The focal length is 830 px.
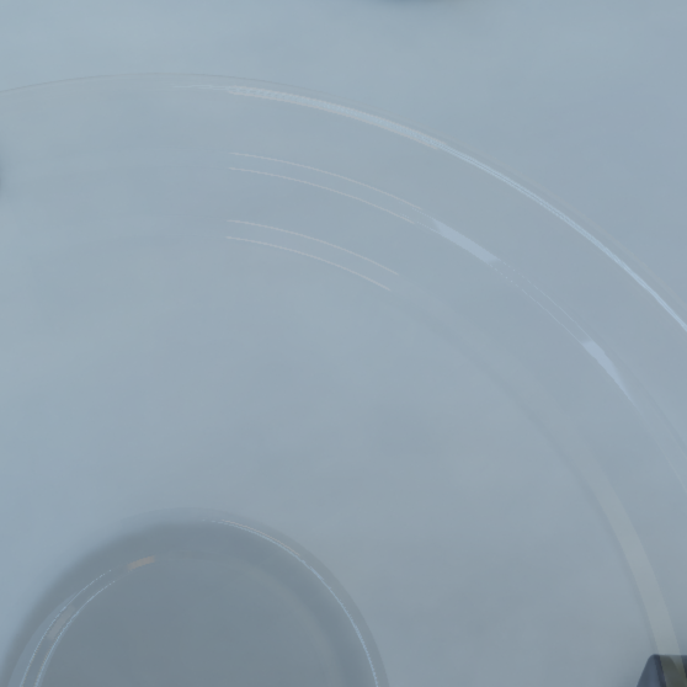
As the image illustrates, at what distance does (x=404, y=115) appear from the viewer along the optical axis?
17.7cm

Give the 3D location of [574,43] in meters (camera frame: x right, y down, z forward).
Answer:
(0.053, -0.070, 0.193)

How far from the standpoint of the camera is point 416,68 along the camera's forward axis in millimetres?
184

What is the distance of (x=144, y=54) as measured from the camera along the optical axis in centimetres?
17.8

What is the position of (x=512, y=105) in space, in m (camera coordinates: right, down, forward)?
(0.036, -0.052, 0.181)

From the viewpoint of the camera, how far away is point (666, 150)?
179 millimetres

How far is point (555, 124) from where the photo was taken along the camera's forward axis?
0.590 feet

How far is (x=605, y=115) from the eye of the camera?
0.183m

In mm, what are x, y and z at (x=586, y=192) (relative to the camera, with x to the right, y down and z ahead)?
(48, -31, 171)

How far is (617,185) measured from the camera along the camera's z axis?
0.173 meters

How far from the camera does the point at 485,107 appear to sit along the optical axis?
180 mm

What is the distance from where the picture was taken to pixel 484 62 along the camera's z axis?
187 mm
